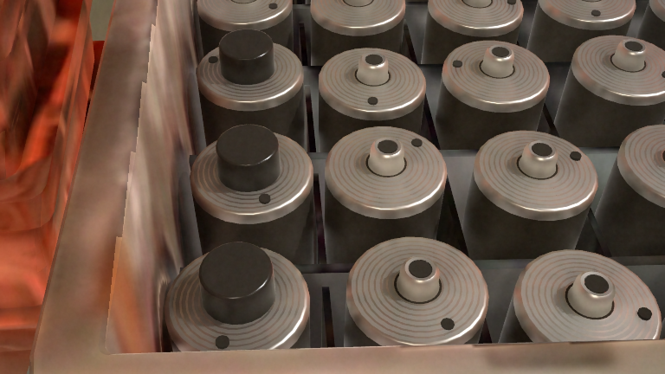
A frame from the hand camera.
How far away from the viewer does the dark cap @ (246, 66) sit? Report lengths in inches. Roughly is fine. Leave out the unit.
9
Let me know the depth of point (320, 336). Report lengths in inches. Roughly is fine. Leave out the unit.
9
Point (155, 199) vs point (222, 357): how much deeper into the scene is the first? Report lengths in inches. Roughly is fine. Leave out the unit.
2
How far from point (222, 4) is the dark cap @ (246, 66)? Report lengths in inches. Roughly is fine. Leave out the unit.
2
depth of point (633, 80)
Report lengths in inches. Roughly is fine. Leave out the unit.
9
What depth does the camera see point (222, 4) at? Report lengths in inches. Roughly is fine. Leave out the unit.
10
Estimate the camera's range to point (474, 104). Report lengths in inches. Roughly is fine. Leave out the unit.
9
